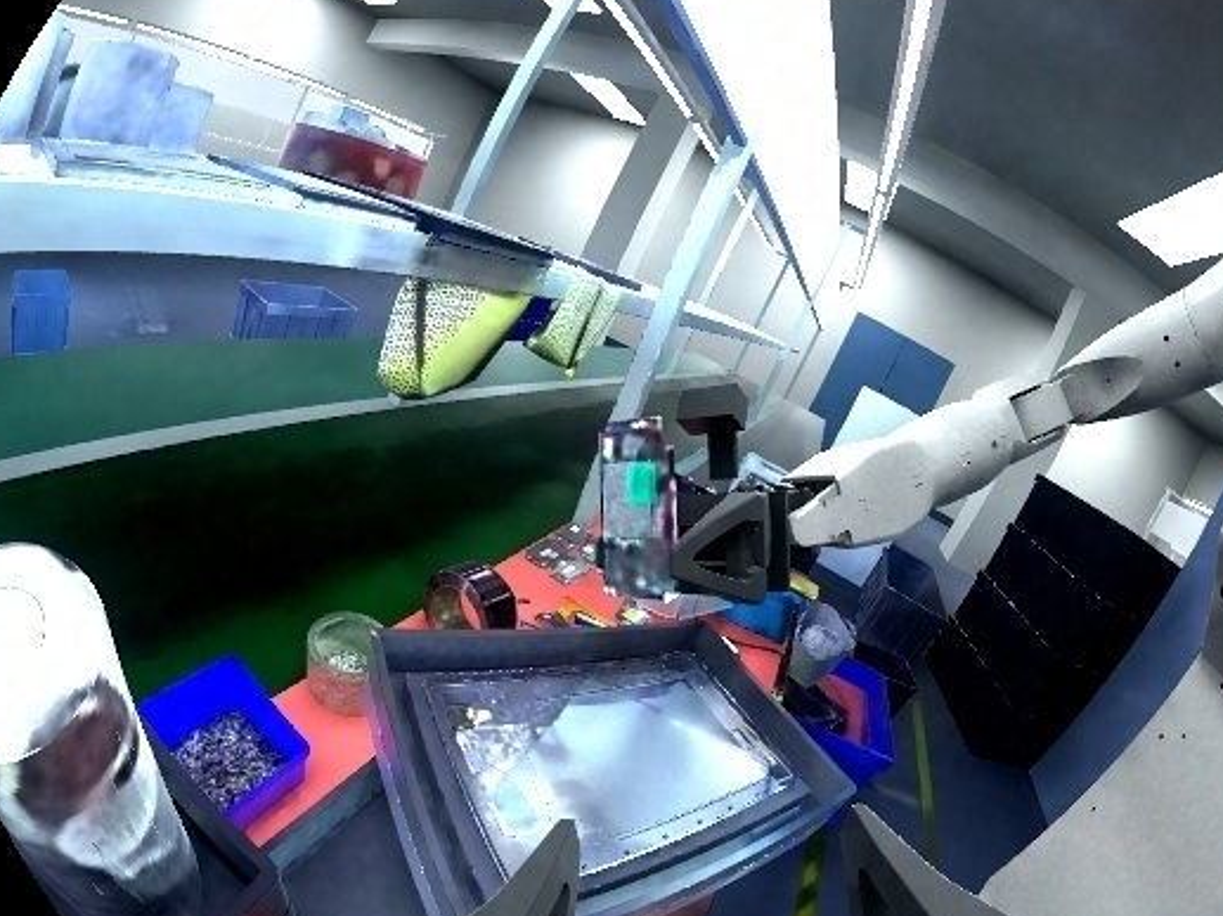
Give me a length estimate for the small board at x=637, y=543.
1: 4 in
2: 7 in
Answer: 1
